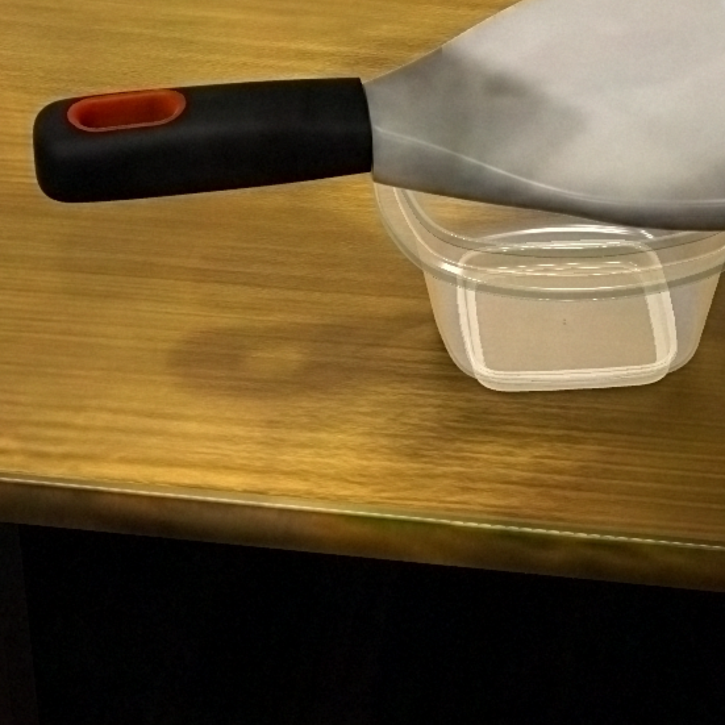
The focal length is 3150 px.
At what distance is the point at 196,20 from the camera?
3.886 feet

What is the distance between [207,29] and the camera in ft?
3.869

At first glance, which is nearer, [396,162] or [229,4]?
[396,162]

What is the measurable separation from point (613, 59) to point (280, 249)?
15.1 cm

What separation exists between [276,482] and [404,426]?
0.156ft

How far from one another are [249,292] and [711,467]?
6.80 inches

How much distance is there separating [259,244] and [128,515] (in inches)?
5.21

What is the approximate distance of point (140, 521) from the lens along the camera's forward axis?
985 mm

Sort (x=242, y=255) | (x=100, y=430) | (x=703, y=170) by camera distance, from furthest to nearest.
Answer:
1. (x=242, y=255)
2. (x=100, y=430)
3. (x=703, y=170)

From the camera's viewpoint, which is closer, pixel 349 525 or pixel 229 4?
pixel 349 525

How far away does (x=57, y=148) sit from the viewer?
0.954 meters

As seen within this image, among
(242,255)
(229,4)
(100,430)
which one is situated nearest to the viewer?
(100,430)

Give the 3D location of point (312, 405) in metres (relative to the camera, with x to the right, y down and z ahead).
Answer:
(-0.016, 0.014, 1.009)

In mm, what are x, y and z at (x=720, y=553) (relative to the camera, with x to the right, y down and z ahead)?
(108, 58, 955)

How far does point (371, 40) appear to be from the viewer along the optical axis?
1.172 metres

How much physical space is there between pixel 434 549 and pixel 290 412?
0.230 feet

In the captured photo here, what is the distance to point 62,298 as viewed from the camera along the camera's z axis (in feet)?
3.459

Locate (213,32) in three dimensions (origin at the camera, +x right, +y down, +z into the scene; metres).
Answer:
(-0.056, -0.123, 1.178)

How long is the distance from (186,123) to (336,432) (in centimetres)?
11.3

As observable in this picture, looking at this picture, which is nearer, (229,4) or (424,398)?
(424,398)

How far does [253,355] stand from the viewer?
1.029 m

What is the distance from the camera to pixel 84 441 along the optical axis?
39.25 inches

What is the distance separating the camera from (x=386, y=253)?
42.15 inches
